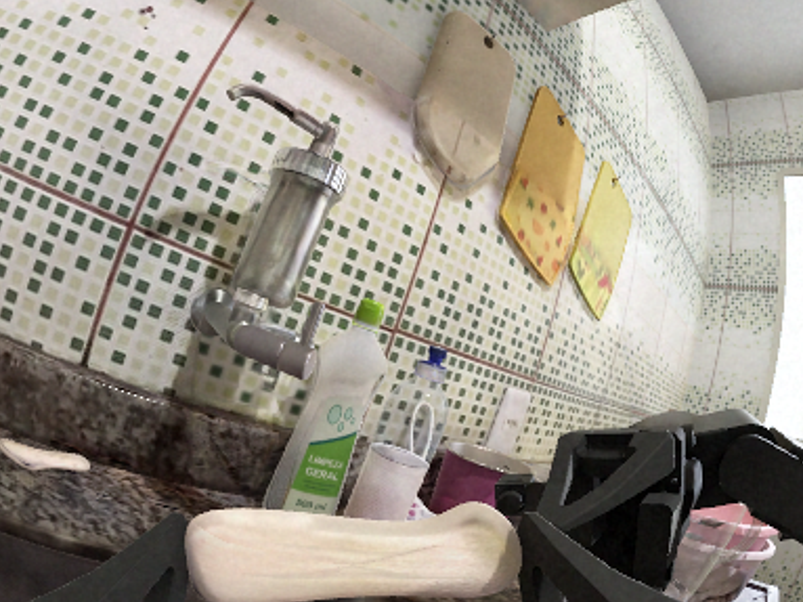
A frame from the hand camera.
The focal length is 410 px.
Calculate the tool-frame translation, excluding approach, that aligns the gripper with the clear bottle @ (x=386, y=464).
2.9 centimeters right and 15.8 centimeters down
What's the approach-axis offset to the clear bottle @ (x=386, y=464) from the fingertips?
19.1 centimeters
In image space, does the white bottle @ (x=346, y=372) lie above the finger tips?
yes
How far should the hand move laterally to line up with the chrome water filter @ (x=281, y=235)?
5.5 centimeters left
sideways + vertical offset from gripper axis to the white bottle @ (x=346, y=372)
0.5 centimeters left and 10.2 centimeters down
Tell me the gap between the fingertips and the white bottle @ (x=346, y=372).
27.3 centimeters
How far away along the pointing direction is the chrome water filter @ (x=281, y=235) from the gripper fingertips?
24.6 centimeters
